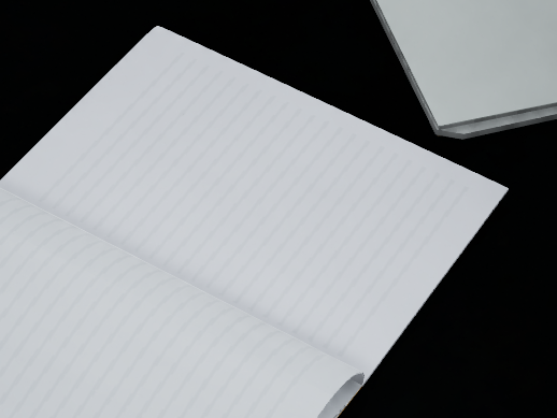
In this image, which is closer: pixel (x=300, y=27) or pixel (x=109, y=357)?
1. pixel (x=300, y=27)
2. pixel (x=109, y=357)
2. pixel (x=109, y=357)
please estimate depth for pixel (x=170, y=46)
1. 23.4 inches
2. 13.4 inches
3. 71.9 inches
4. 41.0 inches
4. 41.0 inches
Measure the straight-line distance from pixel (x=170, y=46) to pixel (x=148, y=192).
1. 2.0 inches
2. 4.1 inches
2. 4.1 inches
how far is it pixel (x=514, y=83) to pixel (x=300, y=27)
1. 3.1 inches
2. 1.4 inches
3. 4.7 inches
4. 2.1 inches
3. 4.7 inches
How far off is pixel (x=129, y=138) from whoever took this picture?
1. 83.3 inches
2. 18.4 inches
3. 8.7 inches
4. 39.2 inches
4. 39.2 inches
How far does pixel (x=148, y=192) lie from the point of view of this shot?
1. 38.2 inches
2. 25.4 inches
1. 38.2 inches
